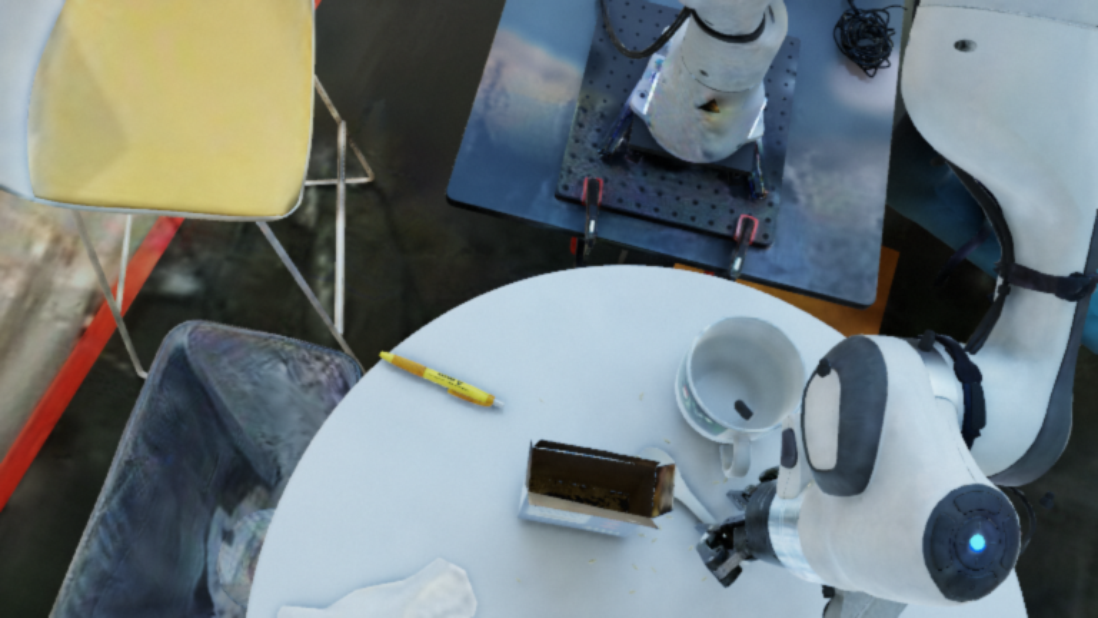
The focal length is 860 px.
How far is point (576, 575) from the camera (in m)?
0.829
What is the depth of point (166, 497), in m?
1.244
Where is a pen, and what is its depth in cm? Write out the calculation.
Position in the image: (483, 399)
Opposite edges: (379, 354), (502, 407)
Apparent span = sqrt((502 - 379)^2 + (407 - 354)^2) = 134 px
Physical span: about 13.8 cm
Distance = focal length * physical span / apparent span = 860 * 13.8 / 134 = 88.6 cm
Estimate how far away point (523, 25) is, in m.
1.264
